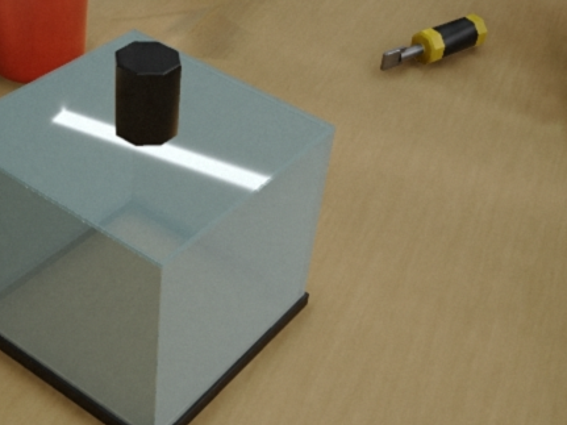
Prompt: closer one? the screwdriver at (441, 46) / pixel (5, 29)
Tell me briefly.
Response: Pixel (5, 29) is closer.

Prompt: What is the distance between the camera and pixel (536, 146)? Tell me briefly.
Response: About 0.528 metres.

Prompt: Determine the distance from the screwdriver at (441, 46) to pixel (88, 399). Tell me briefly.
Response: roughly 0.332 metres

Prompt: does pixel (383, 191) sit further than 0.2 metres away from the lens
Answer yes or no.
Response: Yes.

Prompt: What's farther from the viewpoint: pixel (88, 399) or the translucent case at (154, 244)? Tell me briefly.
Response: Pixel (88, 399) is the farther one.

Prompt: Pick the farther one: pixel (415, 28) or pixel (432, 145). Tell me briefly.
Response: Pixel (415, 28) is the more distant one.

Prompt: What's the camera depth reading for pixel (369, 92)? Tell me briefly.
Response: 0.550 metres.

